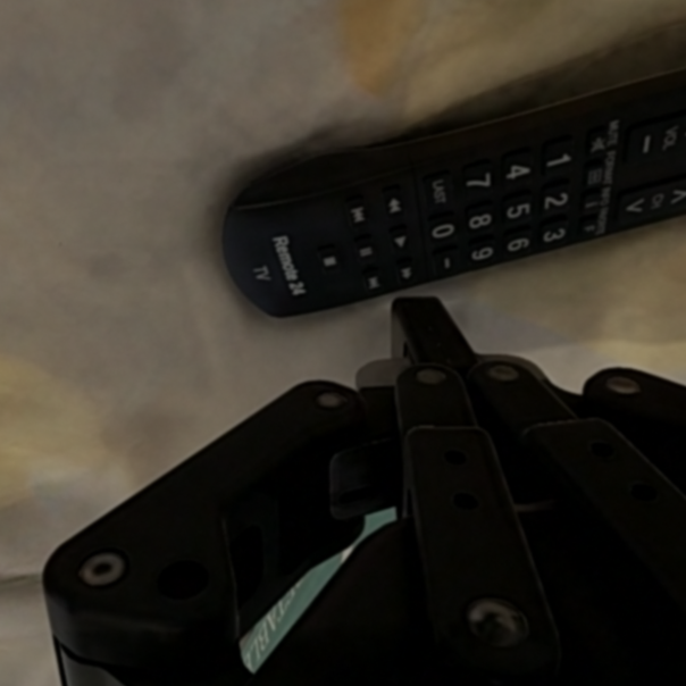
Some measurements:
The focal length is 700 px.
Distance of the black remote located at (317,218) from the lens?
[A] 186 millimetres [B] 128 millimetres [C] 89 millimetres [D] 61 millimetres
A
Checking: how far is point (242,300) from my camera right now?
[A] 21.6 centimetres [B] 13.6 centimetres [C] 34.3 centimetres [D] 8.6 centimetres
A
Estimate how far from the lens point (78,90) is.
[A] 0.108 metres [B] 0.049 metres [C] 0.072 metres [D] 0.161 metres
D
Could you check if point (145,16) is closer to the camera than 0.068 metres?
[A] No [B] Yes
A
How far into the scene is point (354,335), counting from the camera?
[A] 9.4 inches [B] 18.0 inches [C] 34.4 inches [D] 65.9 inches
A
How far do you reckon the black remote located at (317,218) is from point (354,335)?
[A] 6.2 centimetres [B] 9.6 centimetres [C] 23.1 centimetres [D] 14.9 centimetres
A
